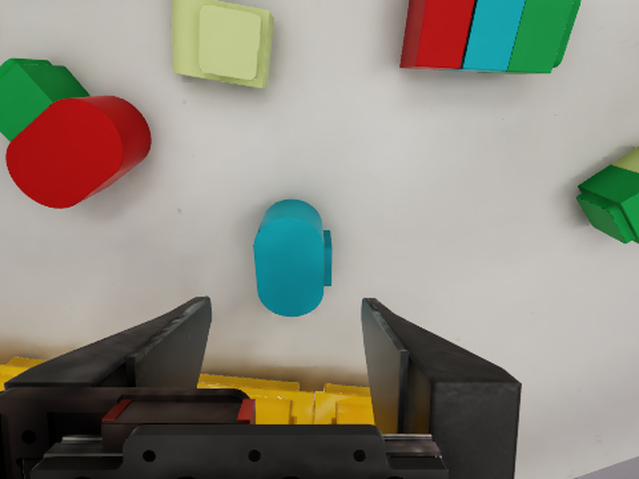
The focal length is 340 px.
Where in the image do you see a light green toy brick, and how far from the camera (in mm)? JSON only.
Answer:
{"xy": [244, 29], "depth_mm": 147}

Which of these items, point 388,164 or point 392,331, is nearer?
point 392,331

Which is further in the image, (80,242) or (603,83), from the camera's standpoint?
(80,242)

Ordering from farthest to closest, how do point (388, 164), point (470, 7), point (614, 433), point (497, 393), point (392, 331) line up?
point (614, 433), point (388, 164), point (470, 7), point (392, 331), point (497, 393)

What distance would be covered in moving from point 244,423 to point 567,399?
31.7 centimetres

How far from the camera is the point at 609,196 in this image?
0.606 feet

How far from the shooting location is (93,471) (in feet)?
0.208

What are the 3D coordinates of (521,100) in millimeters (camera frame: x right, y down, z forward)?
(106, -74, 184)

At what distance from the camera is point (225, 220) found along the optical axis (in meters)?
0.211

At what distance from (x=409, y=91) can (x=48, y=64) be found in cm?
18.3

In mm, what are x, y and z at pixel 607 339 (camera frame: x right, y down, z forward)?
(210, 73, 256)

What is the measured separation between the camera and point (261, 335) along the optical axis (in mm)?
251

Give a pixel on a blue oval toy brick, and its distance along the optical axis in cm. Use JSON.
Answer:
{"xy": [297, 278], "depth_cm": 19.3}

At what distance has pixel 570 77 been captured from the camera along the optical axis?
0.180 meters

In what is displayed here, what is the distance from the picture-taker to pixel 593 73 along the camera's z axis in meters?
0.180

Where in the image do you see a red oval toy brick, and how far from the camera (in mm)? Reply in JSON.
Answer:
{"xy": [75, 157], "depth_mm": 161}

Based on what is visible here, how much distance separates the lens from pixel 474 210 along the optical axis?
211mm

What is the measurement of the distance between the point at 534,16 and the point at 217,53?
133 millimetres

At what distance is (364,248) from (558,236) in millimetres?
121

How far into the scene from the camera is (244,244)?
0.218m
